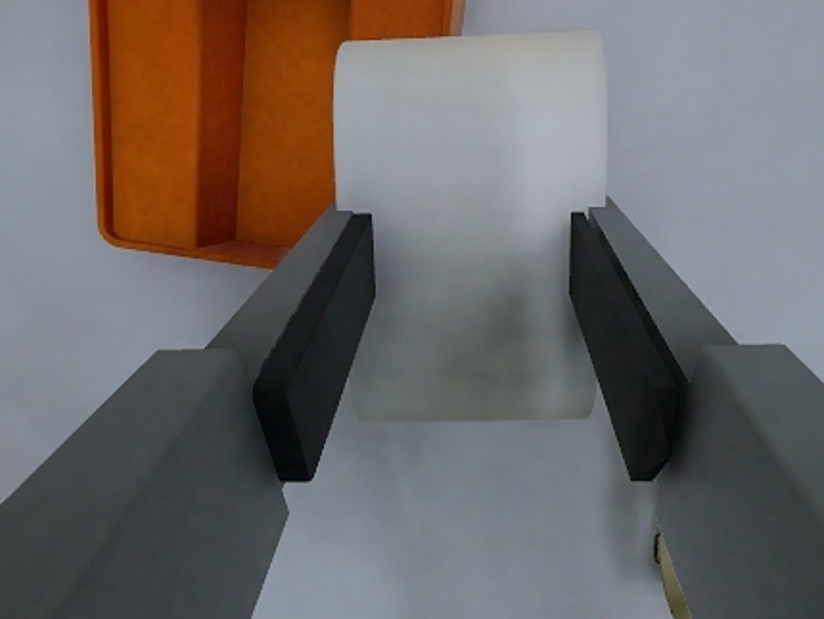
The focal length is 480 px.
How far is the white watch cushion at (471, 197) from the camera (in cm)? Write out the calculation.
Physical span ≈ 6.4 cm
Endpoints: (468, 36), (476, 421)
Apparent span = √((476 − 468)² + (421 − 36)²) = 385 px
Distance = focal length × physical span ÷ apparent span = 480 × 6.4 ÷ 385 = 8.0 cm
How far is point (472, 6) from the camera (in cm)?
16.7
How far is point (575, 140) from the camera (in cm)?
7.3
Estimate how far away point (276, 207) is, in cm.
17.2
